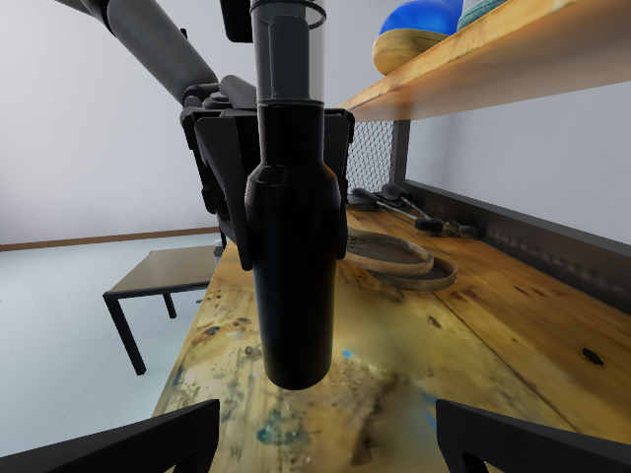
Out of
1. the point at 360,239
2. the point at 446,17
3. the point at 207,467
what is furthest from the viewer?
the point at 360,239

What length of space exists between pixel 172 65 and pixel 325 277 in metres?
0.295

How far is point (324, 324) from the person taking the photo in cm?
10.7

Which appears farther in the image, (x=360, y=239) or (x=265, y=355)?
(x=360, y=239)

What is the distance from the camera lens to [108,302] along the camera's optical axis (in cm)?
105.9

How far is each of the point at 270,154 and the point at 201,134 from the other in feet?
0.184

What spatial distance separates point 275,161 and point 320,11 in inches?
1.67

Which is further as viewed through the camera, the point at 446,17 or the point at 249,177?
the point at 446,17

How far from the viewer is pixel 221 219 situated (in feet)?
0.469

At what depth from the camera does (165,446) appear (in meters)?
0.053

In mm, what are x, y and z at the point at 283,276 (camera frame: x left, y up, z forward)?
(12, -15, 90)

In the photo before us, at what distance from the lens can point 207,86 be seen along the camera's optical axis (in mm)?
251

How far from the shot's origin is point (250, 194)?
0.275 ft

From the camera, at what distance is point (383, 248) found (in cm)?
38.1

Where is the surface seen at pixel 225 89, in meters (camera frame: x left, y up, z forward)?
(0.078, 0.127, 0.212)

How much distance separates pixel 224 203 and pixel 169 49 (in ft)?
0.735

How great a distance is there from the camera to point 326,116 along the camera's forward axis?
0.132 m

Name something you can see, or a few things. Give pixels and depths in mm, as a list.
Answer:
- brown rubber sole (400, 261): 345 mm
- black spray bottle (283, 227): 82 mm
